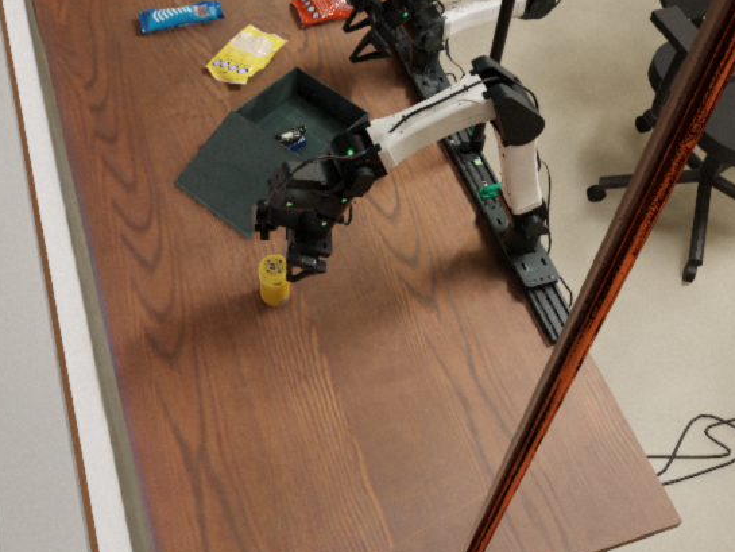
viewer distance to the yellow candy bag at (242, 46) ... 1.95 meters
distance between the blue cookie pack at (151, 20) and the yellow candy bag at (242, 46) ... 0.21 meters
farther of pixel (478, 50) and the blue cookie pack at (151, 20) ... Pixel (478, 50)
distance from camera to pixel (116, 109) ... 1.85 meters
pixel (246, 205)–pixel (708, 258) distance ... 1.57 meters
measured depth of pixel (246, 205) ... 1.70 meters
